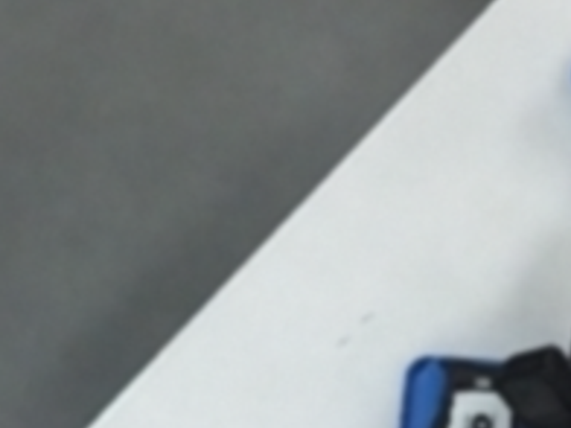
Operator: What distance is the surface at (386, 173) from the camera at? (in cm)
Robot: 124.5 cm
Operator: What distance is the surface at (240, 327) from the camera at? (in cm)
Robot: 116.9 cm
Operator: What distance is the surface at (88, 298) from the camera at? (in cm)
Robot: 203.9 cm
